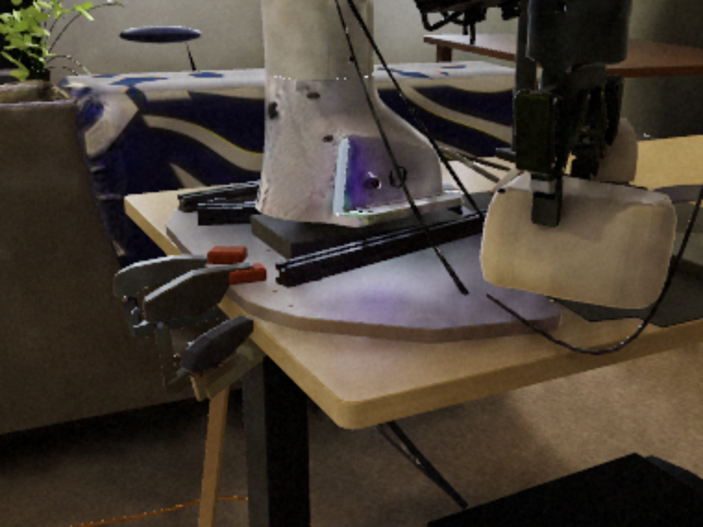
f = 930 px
Depth reading at the white rounded box at 596,256?
685 mm
If you stretched a string from the white rounded box at 596,256 straight to the spot at 542,442, how long would it be?
1494 mm
Which object, the spot at 618,132 or the spot at 542,442, has more distance to the camera?
The spot at 542,442
How far from the camera would you say the spot at 607,322 is?
814 mm
Could you estimate how far the spot at 84,415 is from the camera?
1963 mm
How far does the spot at 102,367 lie from the point of view of this shot?
1929 mm
Depth reading at the spot at 293,26?
885 mm
